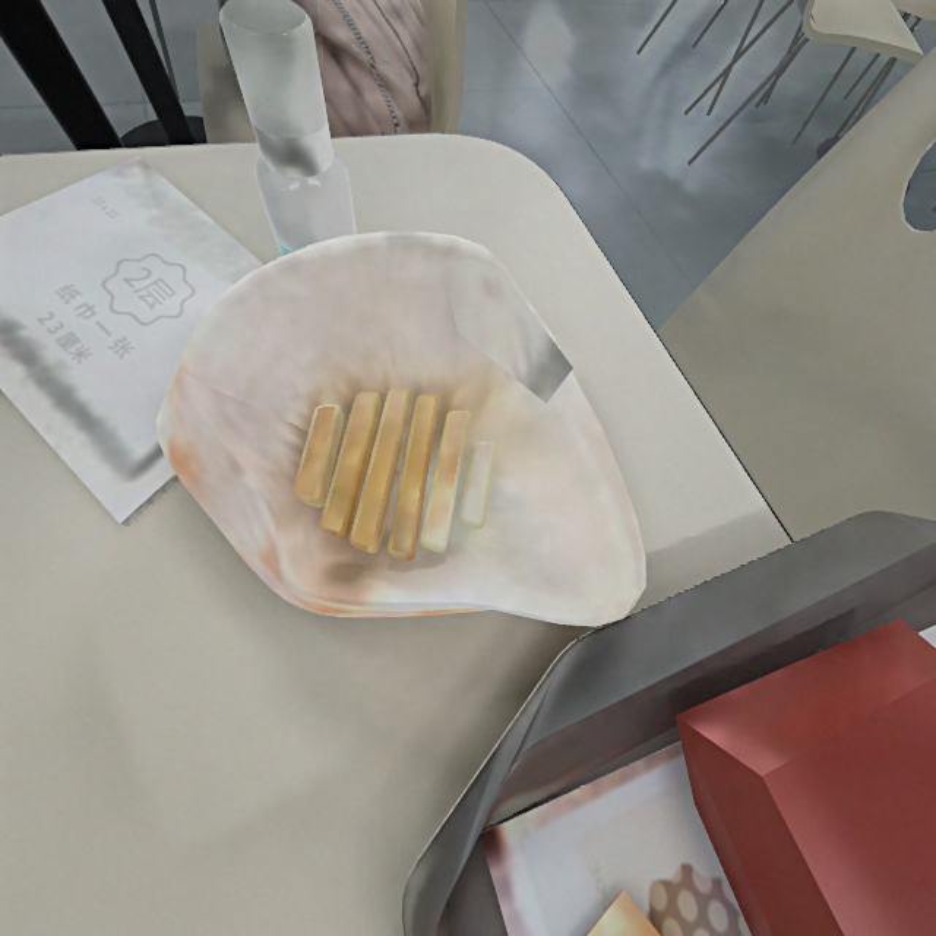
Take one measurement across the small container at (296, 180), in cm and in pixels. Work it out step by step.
Physical size ≈ 3.5 cm
Edge pixels: (258, 191), (346, 167)
Apparent size = √((346 − 258)² + (191 − 167)²) = 91 px
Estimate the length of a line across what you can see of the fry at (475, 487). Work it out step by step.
Physical size ≈ 2.9 cm
Edge pixels: (470, 526), (481, 441)
Apparent size = √((481 − 470)² + (526 − 441)²) = 86 px
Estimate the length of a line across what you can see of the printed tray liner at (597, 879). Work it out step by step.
Physical size ≈ 7.2 cm
Edge pixels: (503, 914), (710, 839)
Apparent size = √((710 − 503)² + (914 − 839)²) = 220 px
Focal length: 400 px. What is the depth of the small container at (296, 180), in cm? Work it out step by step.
Distance = focal length × physical size / apparent size = 400 × 3.5 / 91 = 15.4 cm
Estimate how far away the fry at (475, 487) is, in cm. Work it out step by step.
Distance = focal length × physical size / apparent size = 400 × 2.9 / 86 = 13.5 cm
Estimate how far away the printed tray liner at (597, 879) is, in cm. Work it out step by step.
Distance = focal length × physical size / apparent size = 400 × 7.2 / 220 = 13.1 cm
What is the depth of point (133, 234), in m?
0.21
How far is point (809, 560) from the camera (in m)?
0.16
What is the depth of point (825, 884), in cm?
10.1
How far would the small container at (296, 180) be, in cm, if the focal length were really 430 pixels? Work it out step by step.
Distance = focal length × physical size / apparent size = 430 × 3.5 / 91 = 16.5 cm
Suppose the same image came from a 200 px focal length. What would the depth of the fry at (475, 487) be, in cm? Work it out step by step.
Distance = focal length × physical size / apparent size = 200 × 2.9 / 86 = 6.7 cm
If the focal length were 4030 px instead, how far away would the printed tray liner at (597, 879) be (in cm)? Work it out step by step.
Distance = focal length × physical size / apparent size = 4030 × 7.2 / 220 = 131.9 cm
